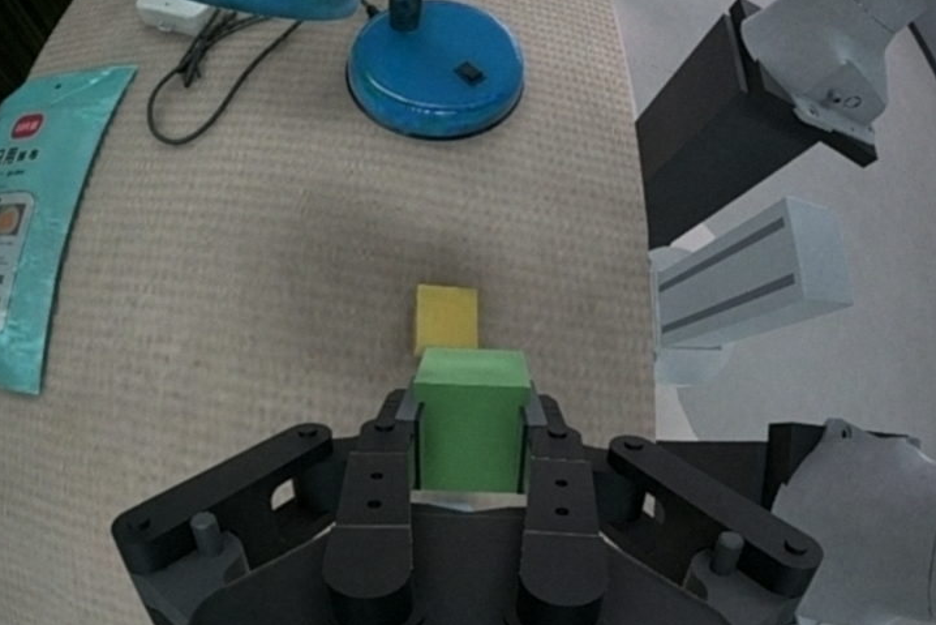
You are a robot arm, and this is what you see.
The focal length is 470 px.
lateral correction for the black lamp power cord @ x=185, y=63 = Left by 24 centimeters.
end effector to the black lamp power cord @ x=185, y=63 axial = 19 centimeters.
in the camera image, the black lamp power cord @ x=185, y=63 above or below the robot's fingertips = Above.
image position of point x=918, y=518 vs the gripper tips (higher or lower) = Lower.
